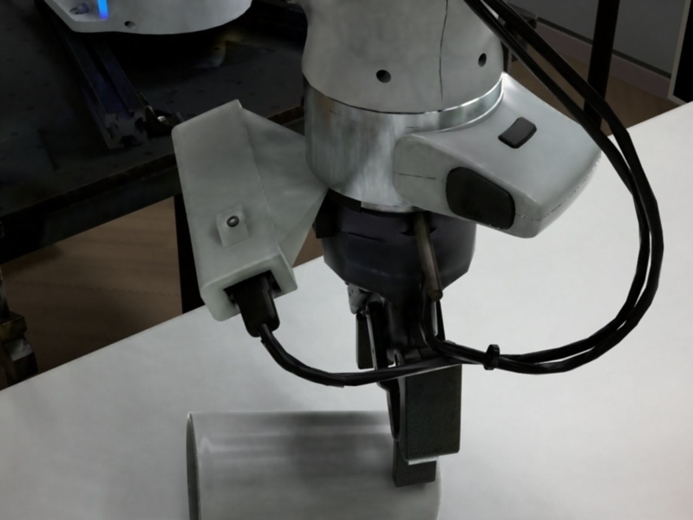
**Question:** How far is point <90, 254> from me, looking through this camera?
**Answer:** approximately 219.0 cm

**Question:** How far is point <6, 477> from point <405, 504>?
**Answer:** approximately 24.3 cm

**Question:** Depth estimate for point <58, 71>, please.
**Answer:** approximately 98.3 cm

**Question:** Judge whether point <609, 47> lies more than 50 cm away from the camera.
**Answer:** yep

